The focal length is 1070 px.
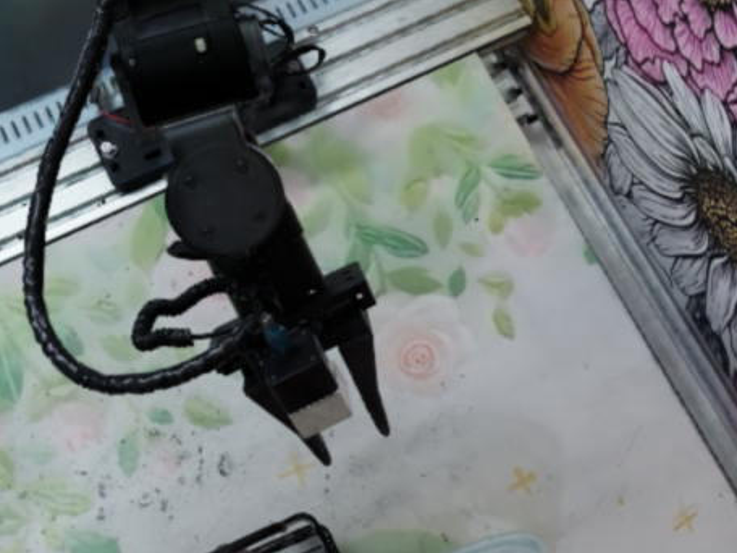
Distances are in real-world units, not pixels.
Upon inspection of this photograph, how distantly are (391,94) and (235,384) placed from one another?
299mm

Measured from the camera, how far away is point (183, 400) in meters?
0.889

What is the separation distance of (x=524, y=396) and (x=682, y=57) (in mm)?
302

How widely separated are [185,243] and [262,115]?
0.427m

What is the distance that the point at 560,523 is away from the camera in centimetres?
86.2

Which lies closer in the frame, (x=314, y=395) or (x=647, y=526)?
(x=314, y=395)

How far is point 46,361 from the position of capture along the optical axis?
89.8cm

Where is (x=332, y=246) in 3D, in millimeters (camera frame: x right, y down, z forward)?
(-32, -26, 930)

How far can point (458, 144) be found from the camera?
3.146 ft

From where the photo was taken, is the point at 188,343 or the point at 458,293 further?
the point at 458,293

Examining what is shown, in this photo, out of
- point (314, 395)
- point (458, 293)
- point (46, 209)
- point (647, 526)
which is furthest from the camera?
point (458, 293)

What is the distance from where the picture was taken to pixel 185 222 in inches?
20.91

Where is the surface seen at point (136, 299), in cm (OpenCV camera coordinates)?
(-19.9, 2.0, 91.4)

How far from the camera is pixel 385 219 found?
3.076 feet

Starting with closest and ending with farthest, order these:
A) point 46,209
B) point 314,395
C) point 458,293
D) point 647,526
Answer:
point 314,395, point 46,209, point 647,526, point 458,293

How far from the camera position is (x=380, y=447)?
0.879m

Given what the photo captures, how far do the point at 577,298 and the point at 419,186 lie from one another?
0.557 feet

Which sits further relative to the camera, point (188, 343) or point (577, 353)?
point (577, 353)

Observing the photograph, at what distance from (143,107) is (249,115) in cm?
6.5

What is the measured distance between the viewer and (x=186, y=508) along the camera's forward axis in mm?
863

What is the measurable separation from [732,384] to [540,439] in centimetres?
19.3

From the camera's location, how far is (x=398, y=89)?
3.197ft

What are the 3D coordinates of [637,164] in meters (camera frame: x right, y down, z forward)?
(0.232, -0.097, 0.920)
